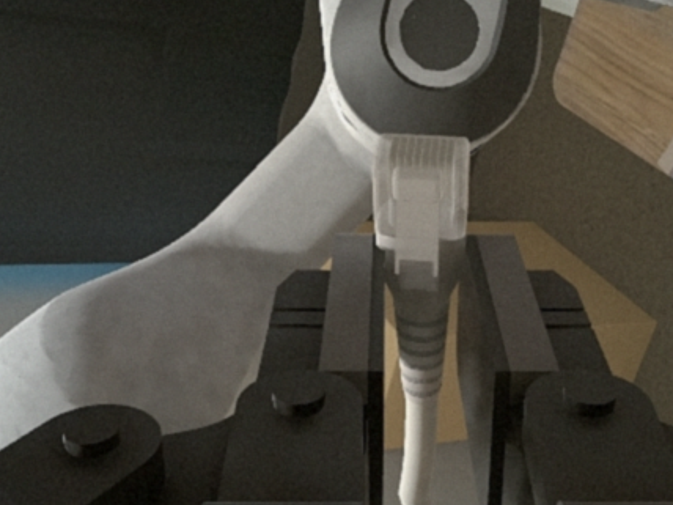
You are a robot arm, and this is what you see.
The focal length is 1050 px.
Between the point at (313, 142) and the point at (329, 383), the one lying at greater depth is the point at (313, 142).
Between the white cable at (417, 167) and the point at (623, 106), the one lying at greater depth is the point at (623, 106).
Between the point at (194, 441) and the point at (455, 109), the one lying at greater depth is the point at (455, 109).
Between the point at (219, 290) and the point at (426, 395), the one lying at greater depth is the point at (219, 290).
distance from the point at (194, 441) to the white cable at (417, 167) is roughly 4.2 cm
